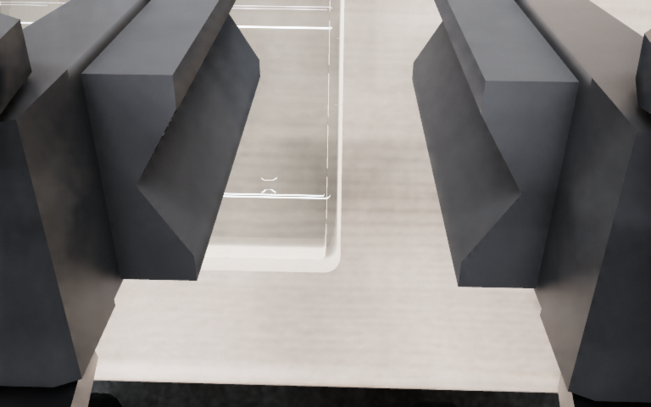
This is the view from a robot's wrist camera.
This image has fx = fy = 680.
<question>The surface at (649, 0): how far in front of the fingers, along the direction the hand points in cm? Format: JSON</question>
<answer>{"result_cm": 4.6}</answer>
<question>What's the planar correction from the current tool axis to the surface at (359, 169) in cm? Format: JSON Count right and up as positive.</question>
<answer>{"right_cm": 0.5, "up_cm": -4.0}</answer>
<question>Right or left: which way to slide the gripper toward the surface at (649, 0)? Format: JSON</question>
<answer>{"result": "right"}</answer>
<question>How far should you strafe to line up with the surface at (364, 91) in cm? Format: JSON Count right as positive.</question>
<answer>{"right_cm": 0.6}</answer>
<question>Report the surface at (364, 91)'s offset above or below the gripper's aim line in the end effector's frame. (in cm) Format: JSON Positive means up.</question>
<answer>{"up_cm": -2.6}</answer>
